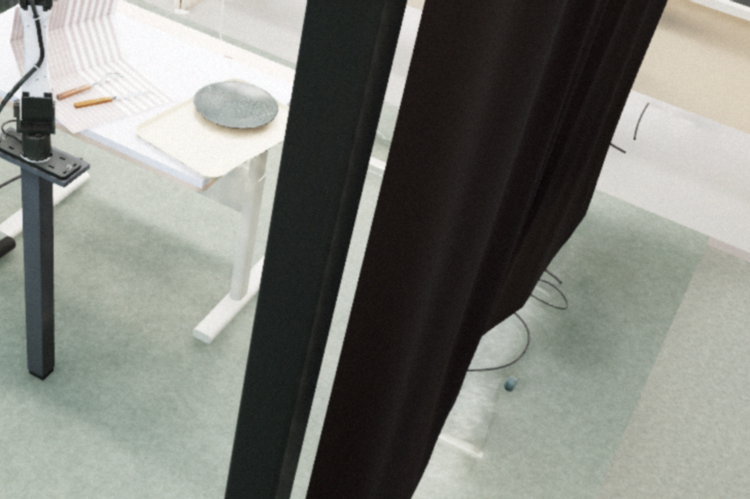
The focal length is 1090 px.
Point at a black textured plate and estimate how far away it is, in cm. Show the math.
Location: (213, 108)
Opposite edges: (193, 104), (278, 104)
Span in the image = 278 - 193 = 85 px
True span ≈ 20.9 cm
Depth = focal length * true span / span in the image = 1090 * 20.9 / 85 = 268.0 cm
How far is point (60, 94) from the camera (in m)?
2.619
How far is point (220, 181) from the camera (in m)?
2.982
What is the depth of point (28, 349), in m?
2.839
